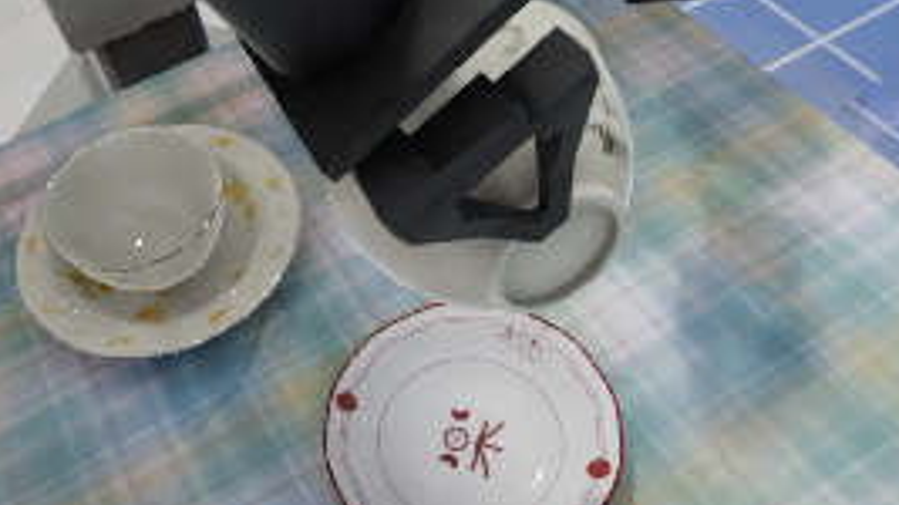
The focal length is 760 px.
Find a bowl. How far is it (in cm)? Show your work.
Pixel: (99, 220)
Opposite edges: (40, 208), (221, 208)
Size in the image = 221 − 40 = 181 px
Real size ≈ 12.5 cm
Distance = focal length × real size / size in the image = 760 × 12.5 / 181 = 52.5 cm
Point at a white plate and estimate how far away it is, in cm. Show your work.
Pixel: (439, 449)
Opposite edges: (323, 441), (622, 441)
Size in the image = 622 − 323 = 299 px
Real size ≈ 18.2 cm
Distance = focal length × real size / size in the image = 760 × 18.2 / 299 = 46.3 cm
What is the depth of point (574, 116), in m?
0.202
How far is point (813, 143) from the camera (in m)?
0.596
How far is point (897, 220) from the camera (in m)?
0.553
